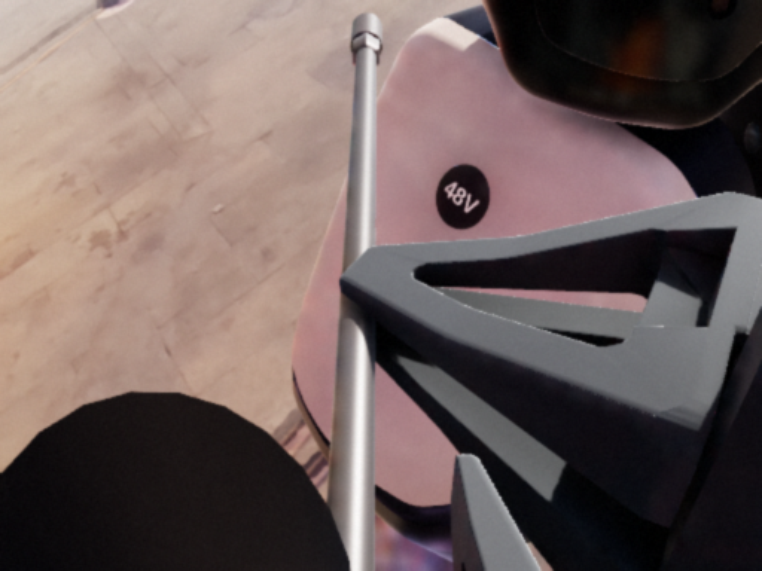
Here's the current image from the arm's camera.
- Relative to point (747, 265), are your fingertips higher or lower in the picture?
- lower
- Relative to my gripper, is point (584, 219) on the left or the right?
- right
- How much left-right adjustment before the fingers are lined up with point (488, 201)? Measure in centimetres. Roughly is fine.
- 8cm to the right
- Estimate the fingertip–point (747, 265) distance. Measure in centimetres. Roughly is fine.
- about 7cm
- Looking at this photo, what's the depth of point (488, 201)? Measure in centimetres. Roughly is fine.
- about 50cm
